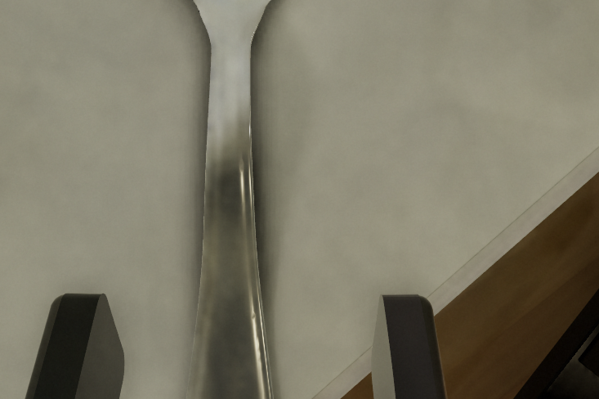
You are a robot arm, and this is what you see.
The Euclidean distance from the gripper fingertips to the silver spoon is 2 in.
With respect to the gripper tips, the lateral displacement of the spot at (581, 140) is 3 in to the right.
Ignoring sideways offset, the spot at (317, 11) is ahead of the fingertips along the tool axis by 3 in.
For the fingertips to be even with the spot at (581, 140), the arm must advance 2 in.
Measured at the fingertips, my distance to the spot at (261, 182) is 2 in.
